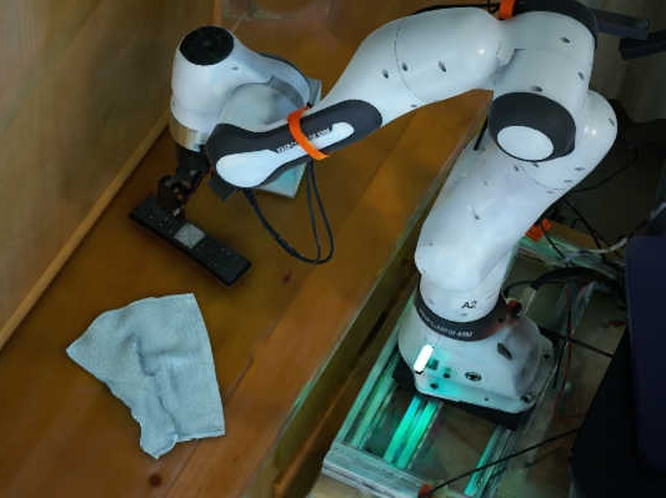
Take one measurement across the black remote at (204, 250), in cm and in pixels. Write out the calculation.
True size: about 19.0 cm
Edges: (138, 203), (242, 277)
Apparent size = sqrt((242 - 138)^2 + (277 - 203)^2) = 128 px
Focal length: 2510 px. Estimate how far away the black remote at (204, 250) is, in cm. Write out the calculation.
Depth = focal length * true size / apparent size = 2510 * 19.0 / 128 = 372.6 cm
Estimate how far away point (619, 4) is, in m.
4.53
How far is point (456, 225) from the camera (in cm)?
323.1
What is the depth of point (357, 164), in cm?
368.6
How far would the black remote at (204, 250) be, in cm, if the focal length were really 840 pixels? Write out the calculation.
Depth = focal length * true size / apparent size = 840 * 19.0 / 128 = 124.7 cm
